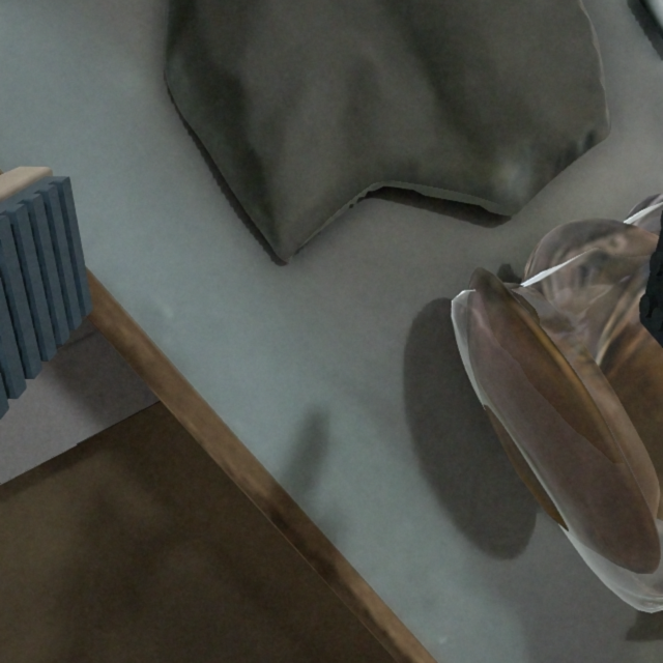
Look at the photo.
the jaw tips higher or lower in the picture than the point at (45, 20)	Lower
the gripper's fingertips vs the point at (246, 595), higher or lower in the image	Higher
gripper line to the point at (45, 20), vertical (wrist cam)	2.3cm up
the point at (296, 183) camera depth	22.7cm
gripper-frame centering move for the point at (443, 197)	3.3cm to the right and 3.7cm down
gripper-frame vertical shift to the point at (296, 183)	2.8cm down
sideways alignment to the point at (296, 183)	2.1cm to the left
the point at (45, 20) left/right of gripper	Left
